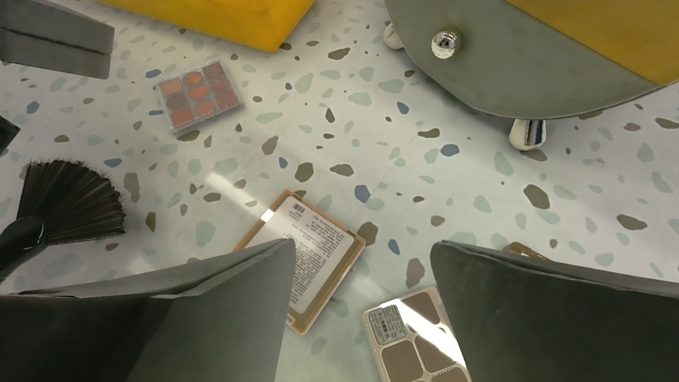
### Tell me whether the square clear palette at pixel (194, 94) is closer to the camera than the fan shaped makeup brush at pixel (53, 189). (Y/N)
N

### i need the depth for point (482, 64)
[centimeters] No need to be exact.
Approx. 20 cm

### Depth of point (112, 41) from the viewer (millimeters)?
Approx. 133 mm

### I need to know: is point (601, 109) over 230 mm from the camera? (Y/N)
N

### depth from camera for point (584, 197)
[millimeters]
Approx. 210 mm

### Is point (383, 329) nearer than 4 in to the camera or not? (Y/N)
N

